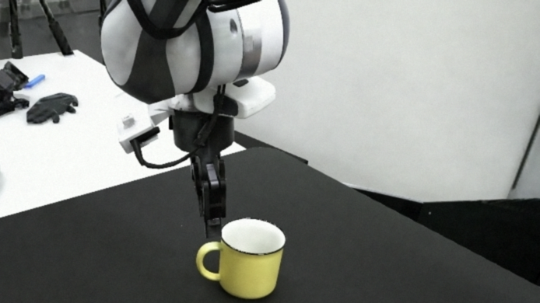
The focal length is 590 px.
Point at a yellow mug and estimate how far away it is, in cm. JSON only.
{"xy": [251, 245], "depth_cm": 89.4}
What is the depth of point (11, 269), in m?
0.85
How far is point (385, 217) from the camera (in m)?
1.10
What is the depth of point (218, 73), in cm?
54.8
